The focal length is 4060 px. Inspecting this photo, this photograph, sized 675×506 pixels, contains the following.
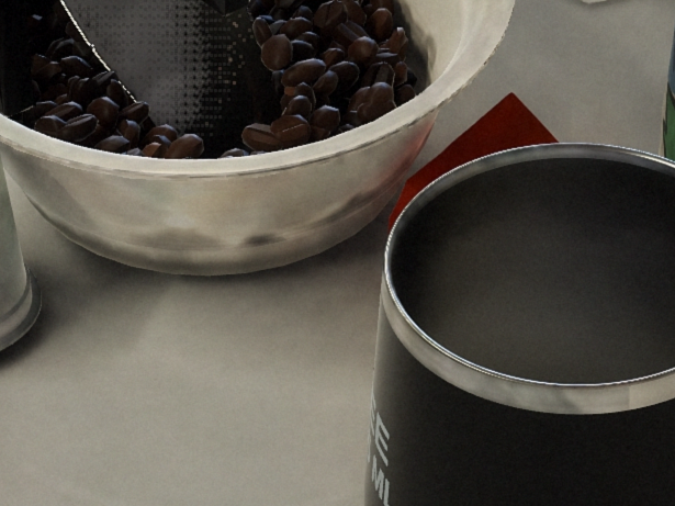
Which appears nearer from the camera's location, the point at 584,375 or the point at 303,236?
the point at 584,375

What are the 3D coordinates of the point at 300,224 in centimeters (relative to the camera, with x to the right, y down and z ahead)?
(-0.9, -0.7, 99.4)

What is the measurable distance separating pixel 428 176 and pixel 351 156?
0.02 m

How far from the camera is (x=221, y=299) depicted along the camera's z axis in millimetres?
1007

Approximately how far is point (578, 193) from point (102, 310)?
17.4 centimetres

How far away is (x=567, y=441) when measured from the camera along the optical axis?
0.81m

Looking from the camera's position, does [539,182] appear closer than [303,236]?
Yes

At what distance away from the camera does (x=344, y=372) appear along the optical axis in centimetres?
98.5

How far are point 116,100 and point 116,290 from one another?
49mm

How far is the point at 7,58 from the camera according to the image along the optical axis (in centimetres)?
86.6

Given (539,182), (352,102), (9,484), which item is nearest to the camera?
(539,182)

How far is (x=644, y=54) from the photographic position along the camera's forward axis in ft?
3.55

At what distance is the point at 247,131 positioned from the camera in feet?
3.32

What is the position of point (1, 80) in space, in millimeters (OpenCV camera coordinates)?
(-72, -37, 870)

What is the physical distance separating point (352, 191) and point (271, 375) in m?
0.05

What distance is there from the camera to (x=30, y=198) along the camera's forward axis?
102.1 cm

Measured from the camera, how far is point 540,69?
107.7 centimetres
